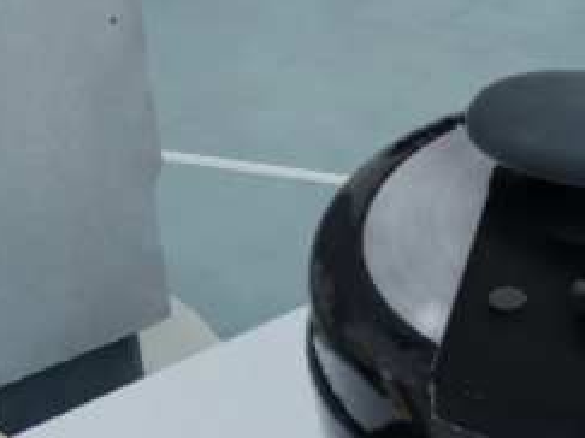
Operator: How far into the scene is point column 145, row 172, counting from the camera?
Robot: 51.6 inches
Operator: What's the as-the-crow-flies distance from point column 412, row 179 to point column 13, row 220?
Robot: 20.4 inches
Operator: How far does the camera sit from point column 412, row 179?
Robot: 32.0 inches
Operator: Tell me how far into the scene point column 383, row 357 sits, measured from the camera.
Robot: 28.6 inches
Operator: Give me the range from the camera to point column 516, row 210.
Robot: 29.8 inches
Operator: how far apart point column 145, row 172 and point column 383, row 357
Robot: 23.8 inches
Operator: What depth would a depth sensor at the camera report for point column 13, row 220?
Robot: 50.1 inches
